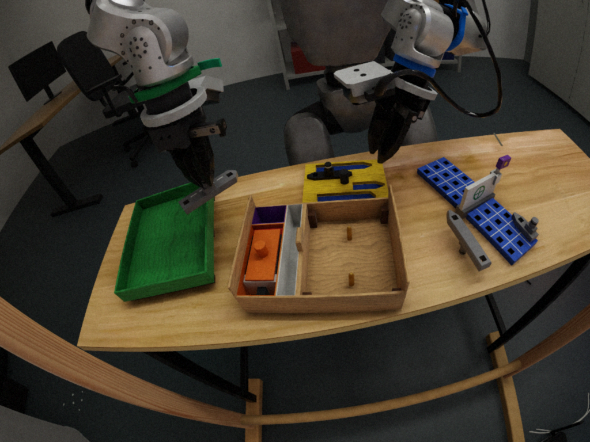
- Tell me how far into the scene the patrol boat at column 527, row 229 sits, measured from the camera. (Unit: cm) Answer in a sentence.
- From the viewpoint of this photo, the patrol boat at column 527, row 229 is 30.1 cm away.
- The screen at column 481, row 191 — depth, in cm? Answer in a sentence.
- The range from the camera to the screen at column 481, row 191 is 34.4 cm.
- Estimate the camera's range to the box at column 358, row 252. (Unit: cm) Answer in a sentence.
- The z-distance from the camera to the box at column 358, row 252 is 35.5 cm.
